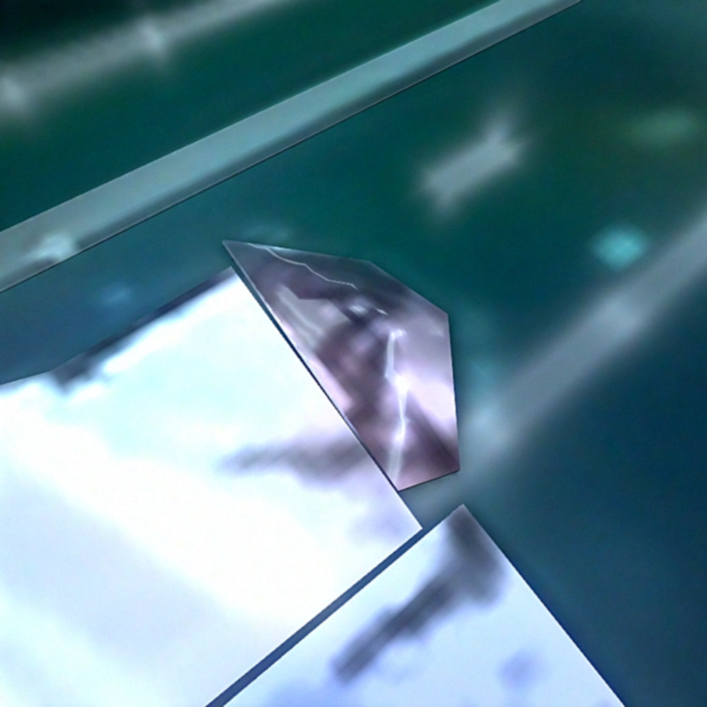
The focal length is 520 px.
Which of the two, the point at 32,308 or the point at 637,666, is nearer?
the point at 637,666

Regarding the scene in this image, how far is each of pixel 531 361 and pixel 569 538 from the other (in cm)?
8.9

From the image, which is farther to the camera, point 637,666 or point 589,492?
point 589,492

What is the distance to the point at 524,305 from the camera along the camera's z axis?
291mm

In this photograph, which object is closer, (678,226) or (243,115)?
(678,226)

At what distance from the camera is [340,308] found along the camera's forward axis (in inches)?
10.53

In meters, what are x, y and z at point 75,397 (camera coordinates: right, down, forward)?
(-0.134, 0.021, 0.248)

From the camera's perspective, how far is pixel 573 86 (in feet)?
1.27

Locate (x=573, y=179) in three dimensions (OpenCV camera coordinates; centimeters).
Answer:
(14.6, -11.5, 34.1)

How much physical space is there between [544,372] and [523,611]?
11.7 cm

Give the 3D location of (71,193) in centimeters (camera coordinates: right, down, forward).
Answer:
(-17.4, -9.9, 31.8)

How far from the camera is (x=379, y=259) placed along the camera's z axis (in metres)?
0.30

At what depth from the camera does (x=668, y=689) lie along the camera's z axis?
0.21m

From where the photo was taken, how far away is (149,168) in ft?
1.06

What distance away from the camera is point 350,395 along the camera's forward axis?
25.3 cm

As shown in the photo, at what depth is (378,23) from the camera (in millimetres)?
421

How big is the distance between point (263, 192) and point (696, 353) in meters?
0.27

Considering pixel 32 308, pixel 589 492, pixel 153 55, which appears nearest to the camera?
pixel 589 492

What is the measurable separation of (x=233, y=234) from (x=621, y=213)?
0.800 feet

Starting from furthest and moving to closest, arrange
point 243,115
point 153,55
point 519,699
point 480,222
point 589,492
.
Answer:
1. point 153,55
2. point 243,115
3. point 480,222
4. point 589,492
5. point 519,699

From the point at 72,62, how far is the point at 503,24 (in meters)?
0.34

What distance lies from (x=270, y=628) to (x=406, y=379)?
0.12 m

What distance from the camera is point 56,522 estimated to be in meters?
0.22
